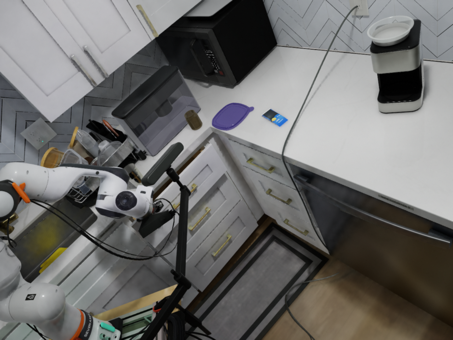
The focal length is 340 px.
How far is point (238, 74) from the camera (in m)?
1.731
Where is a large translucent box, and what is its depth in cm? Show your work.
Location: (157, 115)
Edge pixels: (131, 138), (192, 93)
Size in pixels = √((192 − 131)² + (138 − 93)²) = 76 px
Physical size ≈ 36.6 cm
Distance from the camera = focal length × physical size ÷ size in pixels = 340 × 36.6 ÷ 76 = 163.7 cm
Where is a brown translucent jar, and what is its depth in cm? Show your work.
Location: (192, 122)
Edge pixels: (187, 110), (198, 129)
Size in pixels = √((198 − 187)² + (129 − 110)²) = 22 px
Physical size ≈ 10.0 cm
Distance from the camera = focal length × physical size ÷ size in pixels = 340 × 10.0 ÷ 22 = 154.5 cm
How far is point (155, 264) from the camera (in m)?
1.707
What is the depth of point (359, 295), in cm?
176.6
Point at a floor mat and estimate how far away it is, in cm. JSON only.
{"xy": [249, 316], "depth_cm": 192.0}
